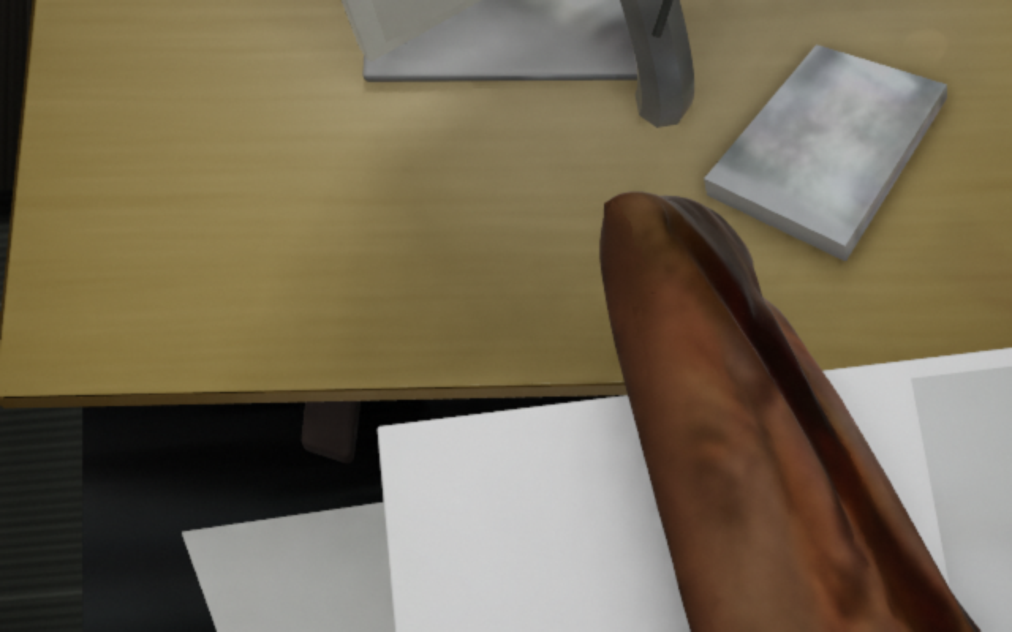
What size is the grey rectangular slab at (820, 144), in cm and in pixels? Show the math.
True size ≈ 15.4 cm
Endpoints: (771, 225), (873, 61)
Apparent size = √((873 − 771)² + (225 − 61)²) = 193 px
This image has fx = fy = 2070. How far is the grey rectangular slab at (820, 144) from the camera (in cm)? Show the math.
Depth = focal length × true size / apparent size = 2070 × 15.4 / 193 = 165.2 cm
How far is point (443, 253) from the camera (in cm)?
157.5
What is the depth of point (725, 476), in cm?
106.0
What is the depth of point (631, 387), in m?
1.102
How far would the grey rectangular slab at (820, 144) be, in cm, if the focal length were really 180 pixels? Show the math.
Depth = focal length × true size / apparent size = 180 × 15.4 / 193 = 14.4 cm
